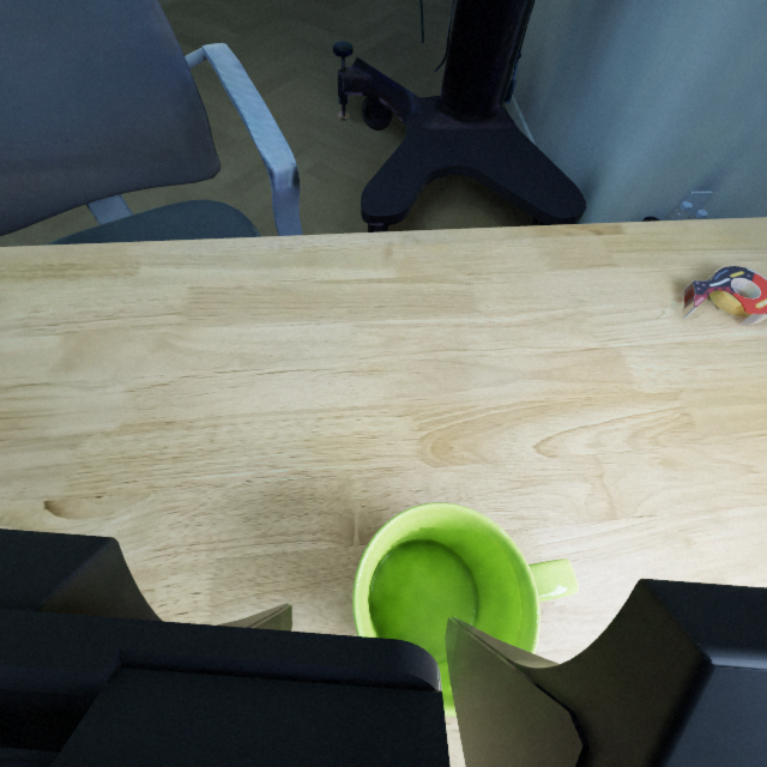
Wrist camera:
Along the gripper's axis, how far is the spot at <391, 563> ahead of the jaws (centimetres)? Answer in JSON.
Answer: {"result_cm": 10.3}
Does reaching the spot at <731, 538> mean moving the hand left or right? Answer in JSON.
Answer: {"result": "right"}
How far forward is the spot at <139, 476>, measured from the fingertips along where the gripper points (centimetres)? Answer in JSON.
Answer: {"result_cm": 14.3}
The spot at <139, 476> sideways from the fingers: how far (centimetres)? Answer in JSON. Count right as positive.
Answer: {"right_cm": -18.4}
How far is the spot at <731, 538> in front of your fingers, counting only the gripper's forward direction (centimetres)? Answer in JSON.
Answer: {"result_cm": 13.4}
